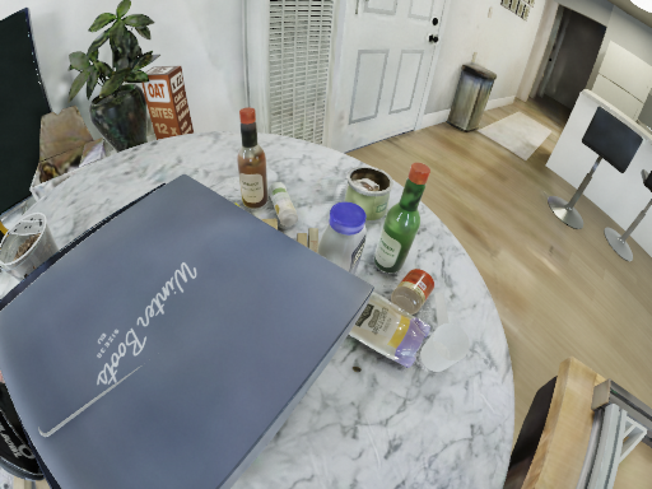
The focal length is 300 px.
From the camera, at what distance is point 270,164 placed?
61.5cm

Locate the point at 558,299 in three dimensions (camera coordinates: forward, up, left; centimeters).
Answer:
(134.1, -31.9, -133.7)

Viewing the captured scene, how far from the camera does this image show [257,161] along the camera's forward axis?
17.70 inches

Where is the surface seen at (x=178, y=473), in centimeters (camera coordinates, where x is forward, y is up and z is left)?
(13.8, -14.8, 9.5)

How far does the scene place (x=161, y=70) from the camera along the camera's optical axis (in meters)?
0.639

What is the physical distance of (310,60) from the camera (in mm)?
1182

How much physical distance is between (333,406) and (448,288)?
0.252 metres

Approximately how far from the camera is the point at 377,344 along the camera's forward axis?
35.1cm

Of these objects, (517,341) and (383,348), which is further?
(517,341)

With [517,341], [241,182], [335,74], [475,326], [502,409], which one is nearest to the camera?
[502,409]

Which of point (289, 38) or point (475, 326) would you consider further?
point (289, 38)

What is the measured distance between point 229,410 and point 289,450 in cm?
15.0

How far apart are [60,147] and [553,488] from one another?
4.214ft

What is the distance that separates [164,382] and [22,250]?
0.346 metres

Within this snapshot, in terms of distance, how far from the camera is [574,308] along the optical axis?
1303mm

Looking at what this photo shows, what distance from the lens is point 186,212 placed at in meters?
0.299

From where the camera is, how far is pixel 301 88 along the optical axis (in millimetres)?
1275

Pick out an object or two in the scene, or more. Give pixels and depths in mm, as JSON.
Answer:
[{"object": "small packet", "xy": [380, 318], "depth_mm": 367}, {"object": "orange snack box", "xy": [168, 106], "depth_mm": 680}, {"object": "potted plant", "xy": [125, 121], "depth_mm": 654}, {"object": "brown sauce bottle", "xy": [255, 177], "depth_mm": 468}, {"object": "green sauce bottle", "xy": [392, 256], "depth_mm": 416}, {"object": "white plastic scoop", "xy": [443, 341], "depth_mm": 368}]
